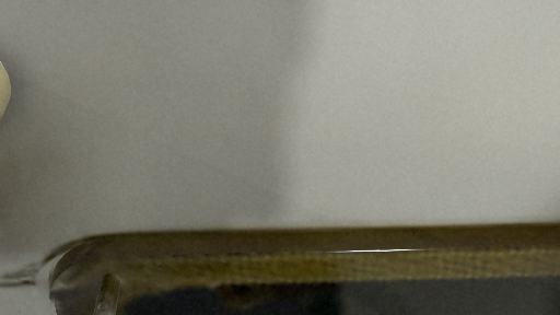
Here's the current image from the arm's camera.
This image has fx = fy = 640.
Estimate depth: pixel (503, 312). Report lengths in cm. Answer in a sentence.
The depth is 18.5 cm.
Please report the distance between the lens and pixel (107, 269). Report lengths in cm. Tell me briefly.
16.4 cm from the camera.
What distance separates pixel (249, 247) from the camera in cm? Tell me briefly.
16.6 cm from the camera.
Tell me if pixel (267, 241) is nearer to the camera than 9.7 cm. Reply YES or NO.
NO
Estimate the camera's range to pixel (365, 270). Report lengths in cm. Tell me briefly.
About 17.1 cm.
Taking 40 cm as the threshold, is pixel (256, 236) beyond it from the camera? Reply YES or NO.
NO
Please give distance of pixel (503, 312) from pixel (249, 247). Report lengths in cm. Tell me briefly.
~7.8 cm
